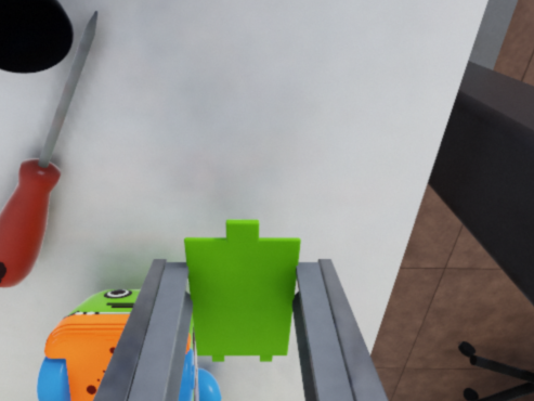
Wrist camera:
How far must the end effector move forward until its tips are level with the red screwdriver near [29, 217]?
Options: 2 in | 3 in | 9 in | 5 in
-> 2 in
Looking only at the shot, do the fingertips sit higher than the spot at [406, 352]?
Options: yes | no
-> yes
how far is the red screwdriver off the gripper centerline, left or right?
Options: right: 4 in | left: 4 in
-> left: 4 in
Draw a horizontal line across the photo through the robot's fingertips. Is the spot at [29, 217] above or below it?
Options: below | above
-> above
